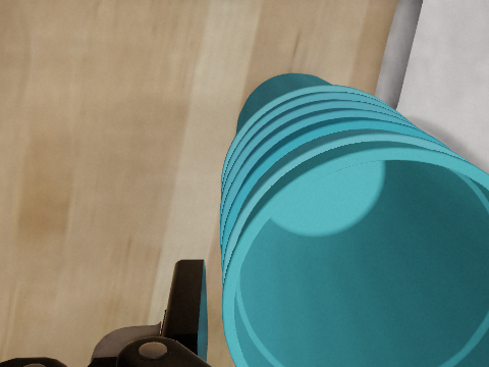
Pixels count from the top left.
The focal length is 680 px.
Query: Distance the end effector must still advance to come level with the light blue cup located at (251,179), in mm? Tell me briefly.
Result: 16 mm.
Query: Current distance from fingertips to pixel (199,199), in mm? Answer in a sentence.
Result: I'd put it at 207 mm.
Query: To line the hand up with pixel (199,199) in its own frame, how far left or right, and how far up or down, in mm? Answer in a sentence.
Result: Move the gripper 51 mm left and 46 mm down.
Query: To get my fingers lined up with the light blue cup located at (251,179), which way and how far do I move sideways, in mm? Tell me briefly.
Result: Probably 28 mm left.
